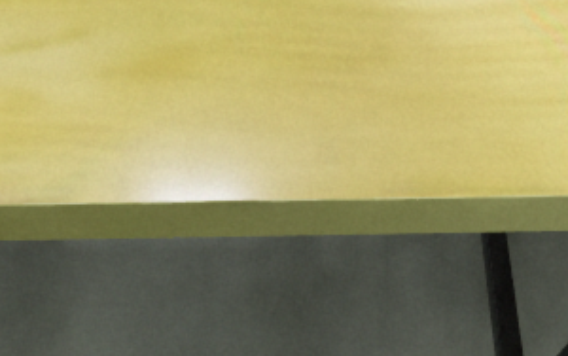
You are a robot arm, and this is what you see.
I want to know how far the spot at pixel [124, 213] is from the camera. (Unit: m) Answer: 0.230 meters
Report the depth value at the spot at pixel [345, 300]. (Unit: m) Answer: 0.976 meters
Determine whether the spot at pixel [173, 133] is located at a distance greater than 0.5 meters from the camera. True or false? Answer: false
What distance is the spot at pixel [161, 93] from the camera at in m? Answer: 0.243 meters
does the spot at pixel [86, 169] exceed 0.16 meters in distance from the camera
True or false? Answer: true
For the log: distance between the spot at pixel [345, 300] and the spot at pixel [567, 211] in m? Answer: 0.767 meters
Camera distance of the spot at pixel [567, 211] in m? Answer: 0.224 meters
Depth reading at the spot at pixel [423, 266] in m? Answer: 0.991 meters
